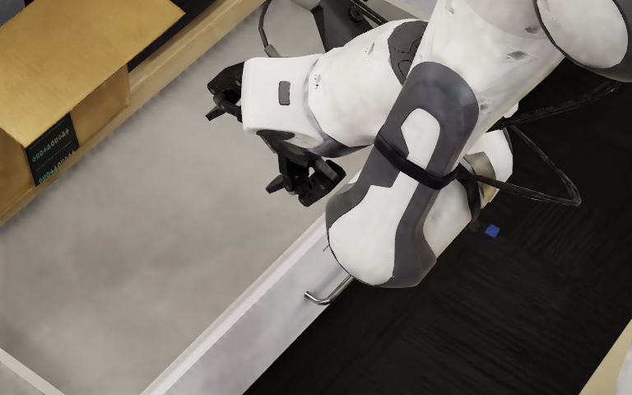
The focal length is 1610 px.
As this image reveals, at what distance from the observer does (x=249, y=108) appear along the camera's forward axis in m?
1.370

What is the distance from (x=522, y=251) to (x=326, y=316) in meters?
0.361

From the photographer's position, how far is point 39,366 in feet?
5.863

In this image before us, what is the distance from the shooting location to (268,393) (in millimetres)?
2581

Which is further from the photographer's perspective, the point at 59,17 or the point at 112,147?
the point at 112,147

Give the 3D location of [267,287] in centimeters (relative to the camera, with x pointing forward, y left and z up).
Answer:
(171.2, 5.1, -9.6)

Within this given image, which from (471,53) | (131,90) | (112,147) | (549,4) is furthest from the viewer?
(112,147)

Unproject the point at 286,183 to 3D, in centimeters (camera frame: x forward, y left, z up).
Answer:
(153.5, 2.8, 1.4)

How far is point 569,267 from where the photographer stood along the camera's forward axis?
2731 mm

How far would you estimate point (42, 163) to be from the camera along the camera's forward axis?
1.687 metres

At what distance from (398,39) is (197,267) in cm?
66.2

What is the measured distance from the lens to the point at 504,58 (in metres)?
1.130

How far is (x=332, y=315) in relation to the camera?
267.7 cm

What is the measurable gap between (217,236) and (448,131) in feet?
2.530

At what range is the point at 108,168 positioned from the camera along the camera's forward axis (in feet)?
6.476

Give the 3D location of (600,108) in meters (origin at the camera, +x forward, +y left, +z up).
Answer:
(2.965, -0.522, 0.164)

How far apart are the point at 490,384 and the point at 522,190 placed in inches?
50.92

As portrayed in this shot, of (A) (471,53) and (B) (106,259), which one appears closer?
(A) (471,53)

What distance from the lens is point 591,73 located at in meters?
3.022

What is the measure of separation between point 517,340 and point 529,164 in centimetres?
38.5

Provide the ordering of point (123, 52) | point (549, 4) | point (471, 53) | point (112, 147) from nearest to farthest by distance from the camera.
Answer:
point (549, 4), point (471, 53), point (123, 52), point (112, 147)

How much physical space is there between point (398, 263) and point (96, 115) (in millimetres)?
555
